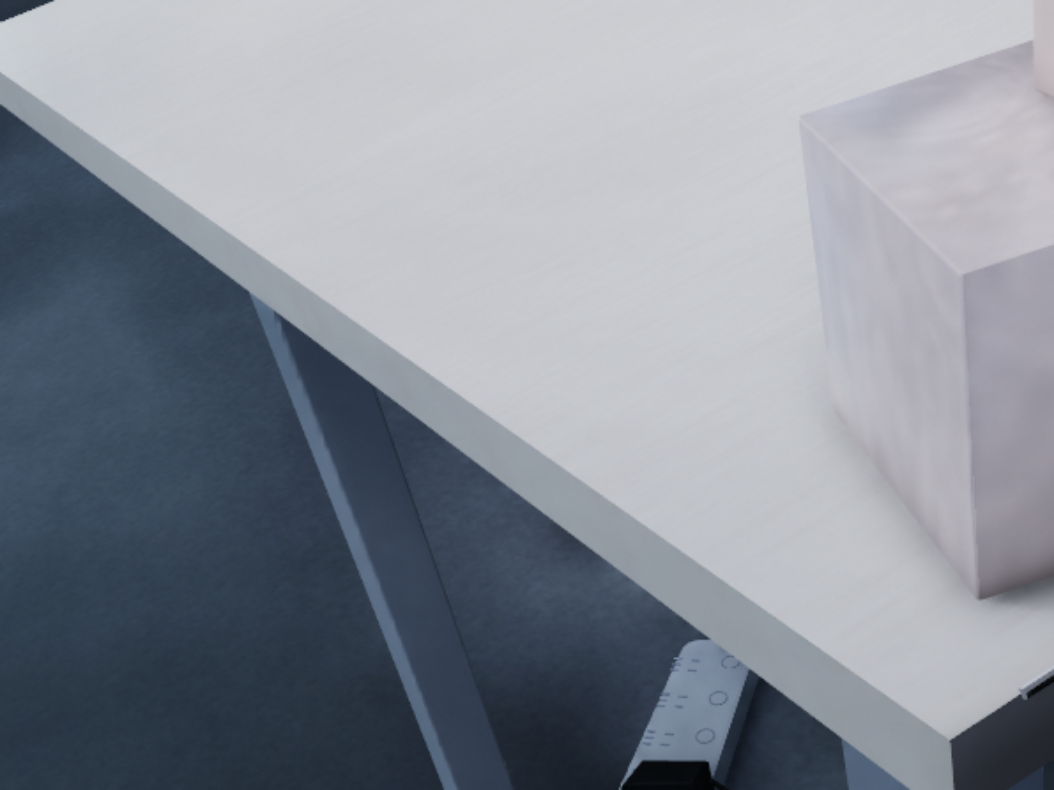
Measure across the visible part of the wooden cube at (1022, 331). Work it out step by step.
Actual span ~ 11.2 cm
Edge pixels: (989, 53), (1052, 575)
Span in the image = sqrt((1052 - 989)**2 + (575 - 53)**2) = 526 px
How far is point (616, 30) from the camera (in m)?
0.598
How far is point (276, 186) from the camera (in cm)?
55.9
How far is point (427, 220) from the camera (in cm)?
51.2
